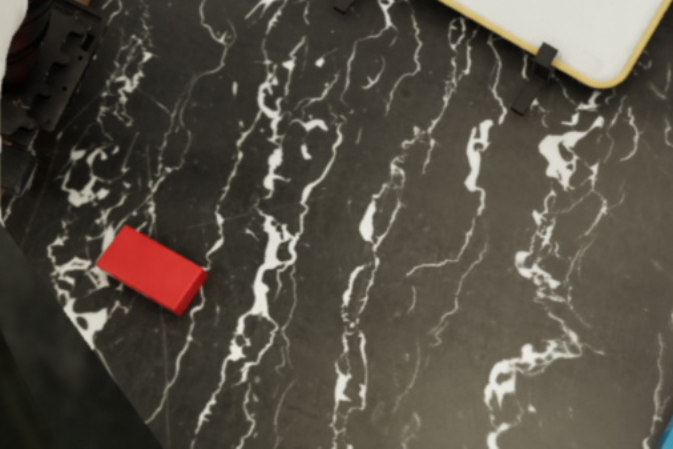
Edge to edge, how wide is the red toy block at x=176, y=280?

30 millimetres wide.

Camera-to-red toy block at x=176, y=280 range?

Roughly 522 millimetres.

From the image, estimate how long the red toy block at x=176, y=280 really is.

It's about 60 millimetres long.

